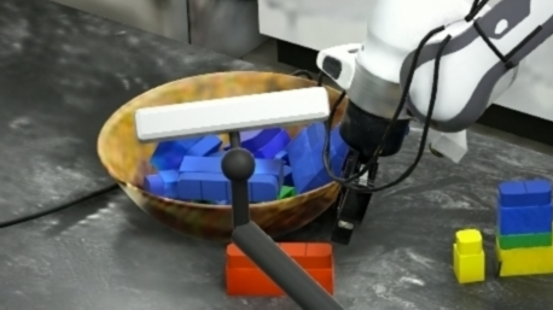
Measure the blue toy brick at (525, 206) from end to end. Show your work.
Real size ≈ 6.5 cm
Opposite edges: (497, 209), (552, 205)
Size in pixels = √((552 - 497)² + (209 - 205)²) = 55 px
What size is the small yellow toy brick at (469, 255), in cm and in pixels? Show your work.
Real size ≈ 6.3 cm
Opposite edges: (469, 229), (469, 282)
Size in pixels = 282 - 229 = 53 px
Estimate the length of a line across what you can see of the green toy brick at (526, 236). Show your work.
Real size ≈ 6.6 cm
Opposite edges: (496, 236), (552, 236)
Size in pixels = 552 - 496 = 56 px
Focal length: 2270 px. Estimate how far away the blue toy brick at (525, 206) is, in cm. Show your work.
Depth = focal length · real size / size in pixels = 2270 · 6.5 / 55 = 268.3 cm
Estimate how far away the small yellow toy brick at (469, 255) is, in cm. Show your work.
Depth = focal length · real size / size in pixels = 2270 · 6.3 / 53 = 269.8 cm
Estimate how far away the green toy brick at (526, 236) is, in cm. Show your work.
Depth = focal length · real size / size in pixels = 2270 · 6.6 / 56 = 267.5 cm
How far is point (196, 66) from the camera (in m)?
3.220
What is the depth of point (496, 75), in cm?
237.9
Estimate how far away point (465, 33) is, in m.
2.380
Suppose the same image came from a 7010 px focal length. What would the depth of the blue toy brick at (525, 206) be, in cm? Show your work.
Depth = focal length · real size / size in pixels = 7010 · 6.5 / 55 = 828.5 cm
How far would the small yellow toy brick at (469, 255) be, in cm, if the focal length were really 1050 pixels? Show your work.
Depth = focal length · real size / size in pixels = 1050 · 6.3 / 53 = 124.8 cm
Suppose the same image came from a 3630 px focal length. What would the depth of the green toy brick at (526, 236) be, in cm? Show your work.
Depth = focal length · real size / size in pixels = 3630 · 6.6 / 56 = 427.8 cm
